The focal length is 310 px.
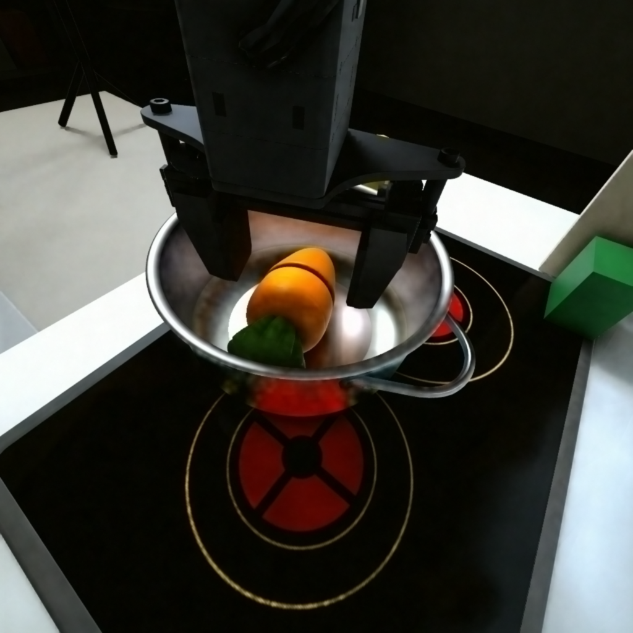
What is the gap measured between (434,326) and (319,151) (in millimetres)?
68

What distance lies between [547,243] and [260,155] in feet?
0.848

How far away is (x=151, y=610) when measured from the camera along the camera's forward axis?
0.095m

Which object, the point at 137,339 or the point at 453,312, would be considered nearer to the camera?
the point at 137,339

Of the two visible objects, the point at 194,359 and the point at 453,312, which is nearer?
the point at 194,359

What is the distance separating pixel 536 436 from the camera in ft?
0.452

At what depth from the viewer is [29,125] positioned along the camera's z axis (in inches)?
22.80

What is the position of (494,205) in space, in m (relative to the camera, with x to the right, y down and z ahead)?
(0.157, -0.098, 0.269)

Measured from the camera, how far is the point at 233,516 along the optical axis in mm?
111

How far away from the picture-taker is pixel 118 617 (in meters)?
0.093

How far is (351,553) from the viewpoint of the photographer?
0.107 m

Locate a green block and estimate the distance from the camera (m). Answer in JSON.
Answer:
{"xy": [595, 308], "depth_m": 0.164}

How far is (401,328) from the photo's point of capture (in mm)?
162

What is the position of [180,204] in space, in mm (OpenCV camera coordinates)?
(-48, -39, 107)

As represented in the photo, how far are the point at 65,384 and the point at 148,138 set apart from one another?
608 mm

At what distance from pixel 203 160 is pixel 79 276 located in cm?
33.6

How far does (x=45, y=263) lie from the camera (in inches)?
14.07

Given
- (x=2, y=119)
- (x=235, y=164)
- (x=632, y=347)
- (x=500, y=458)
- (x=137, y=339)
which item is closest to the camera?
(x=235, y=164)
